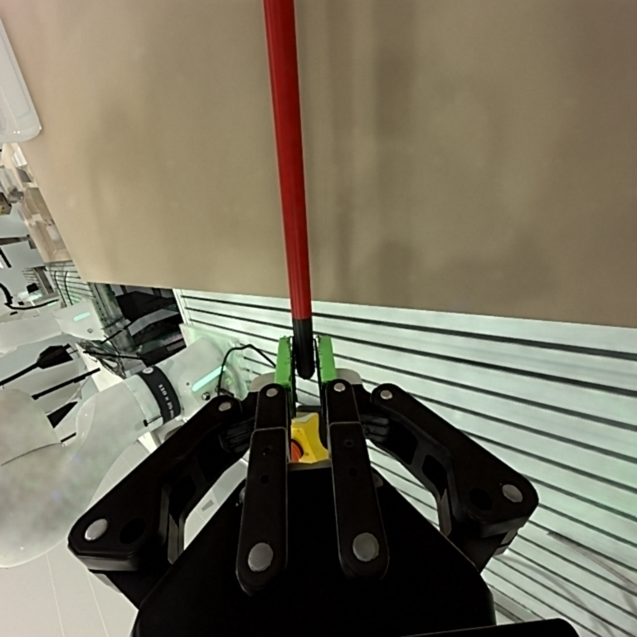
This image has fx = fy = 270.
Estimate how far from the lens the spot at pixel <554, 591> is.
Roughly 12.1 inches.

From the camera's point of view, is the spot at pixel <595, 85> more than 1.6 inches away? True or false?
True.

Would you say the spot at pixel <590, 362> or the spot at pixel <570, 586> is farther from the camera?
The spot at pixel <570, 586>.

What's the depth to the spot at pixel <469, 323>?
Roughly 10.2 inches.

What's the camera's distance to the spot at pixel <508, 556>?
Roughly 12.9 inches.

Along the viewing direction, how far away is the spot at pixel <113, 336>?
Roughly 53.0 inches.

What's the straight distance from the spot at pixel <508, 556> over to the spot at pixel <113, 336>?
Roughly 63.4 inches.

